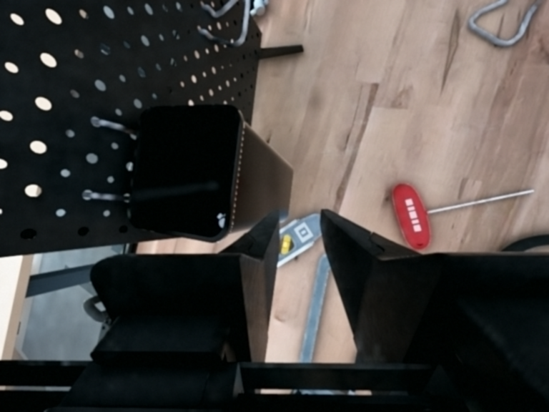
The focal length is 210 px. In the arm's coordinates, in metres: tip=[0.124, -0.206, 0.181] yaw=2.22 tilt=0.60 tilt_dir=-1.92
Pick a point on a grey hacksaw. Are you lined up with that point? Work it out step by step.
Grey hacksaw: pixel (319, 285)
Where the gripper would land if lowered vertically: (334, 216)
Error right in the picture ≈ -0.021 m
Error up in the picture ≈ -0.092 m
Picture right, in the arm's axes = (cos(yaw), sin(yaw)) = (cos(2.22), sin(2.22)) = (-0.605, 0.797)
Picture up, in the arm's axes = (-sin(yaw), cos(yaw)) = (-0.797, -0.605)
Move = error right × picture right + error up × picture up = -0.021 × (-0.605, 0.797) + (-0.092) × (-0.797, -0.605) = (0.086, 0.039) m
Goal = tip + move = (0.124, -0.206) + (0.086, 0.039) = (0.210, -0.167) m
Distance to move = √(0.086² + 0.039²) = 0.094 m
Lined up (within 0.02 m)? 0.094 ≥ 0.02, so no
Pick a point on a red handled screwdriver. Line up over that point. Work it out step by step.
Red handled screwdriver: pixel (406, 199)
Where the gripper would land if lowered vertically: (334, 216)
Error right in the picture ≈ 0.082 m
Error up in the picture ≈ 0.019 m
Picture right, in the arm's axes = (cos(yaw), sin(yaw)) = (cos(2.22), sin(2.22)) = (-0.605, 0.797)
Picture up, in the arm's axes = (-sin(yaw), cos(yaw)) = (-0.797, -0.605)
Move = error right × picture right + error up × picture up = 0.082 × (-0.605, 0.797) + 0.019 × (-0.797, -0.605) = (-0.065, 0.054) m
Goal = tip + move = (0.124, -0.206) + (-0.065, 0.054) = (0.059, -0.152) m
Distance to move = √((-0.065)² + 0.054²) = 0.085 m
Already lined up (within 0.02 m)? 0.085 ≥ 0.02, so no
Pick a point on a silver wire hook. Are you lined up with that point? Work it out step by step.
Silver wire hook: pixel (490, 38)
Where the gripper would land if lowered vertically: (334, 216)
Error right in the picture ≈ 0.170 m
Error up in the picture ≈ 0.194 m
Picture right, in the arm's axes = (cos(yaw), sin(yaw)) = (cos(2.22), sin(2.22)) = (-0.605, 0.797)
Picture up, in the arm's axes = (-sin(yaw), cos(yaw)) = (-0.797, -0.605)
Move = error right × picture right + error up × picture up = 0.170 × (-0.605, 0.797) + 0.194 × (-0.797, -0.605) = (-0.257, 0.018) m
Goal = tip + move = (0.124, -0.206) + (-0.257, 0.018) = (-0.133, -0.188) m
Distance to move = √((-0.257)² + 0.018²) = 0.258 m
Lined up (within 0.02 m)? 0.258 ≥ 0.02, so no
